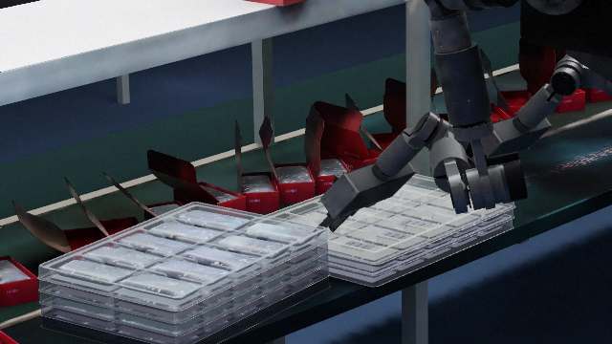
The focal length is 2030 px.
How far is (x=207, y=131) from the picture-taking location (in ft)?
14.720

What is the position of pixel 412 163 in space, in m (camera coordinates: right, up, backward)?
(0.214, 0.016, -4.071)

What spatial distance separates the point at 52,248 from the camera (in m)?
3.723

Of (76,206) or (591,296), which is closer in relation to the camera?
(76,206)

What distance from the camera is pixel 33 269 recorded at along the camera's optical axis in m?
3.611

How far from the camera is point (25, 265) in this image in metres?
3.638

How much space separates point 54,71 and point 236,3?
1.685ft

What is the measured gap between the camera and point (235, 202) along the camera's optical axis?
151.70 inches

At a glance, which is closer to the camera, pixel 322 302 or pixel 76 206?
pixel 322 302

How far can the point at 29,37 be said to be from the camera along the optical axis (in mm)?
3506

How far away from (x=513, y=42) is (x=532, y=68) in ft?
2.132

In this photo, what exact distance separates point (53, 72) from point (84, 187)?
76.7 centimetres

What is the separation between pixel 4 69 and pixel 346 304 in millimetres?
705

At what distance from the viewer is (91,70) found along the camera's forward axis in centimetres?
341.3

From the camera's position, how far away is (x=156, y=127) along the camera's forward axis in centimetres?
452.7

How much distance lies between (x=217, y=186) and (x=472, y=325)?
4.863 ft

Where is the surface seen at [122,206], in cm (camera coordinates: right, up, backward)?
(-35.7, -6.8, -396.2)

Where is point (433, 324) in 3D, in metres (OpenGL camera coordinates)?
(0.330, -0.394, -5.247)

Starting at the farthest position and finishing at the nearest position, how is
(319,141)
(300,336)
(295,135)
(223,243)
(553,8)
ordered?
(300,336), (295,135), (319,141), (223,243), (553,8)

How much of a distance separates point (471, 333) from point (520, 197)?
2.146 meters

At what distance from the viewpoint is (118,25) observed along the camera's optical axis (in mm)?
3589

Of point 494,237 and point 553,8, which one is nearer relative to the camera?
point 553,8

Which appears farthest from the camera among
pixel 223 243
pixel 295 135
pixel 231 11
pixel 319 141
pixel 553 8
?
pixel 295 135
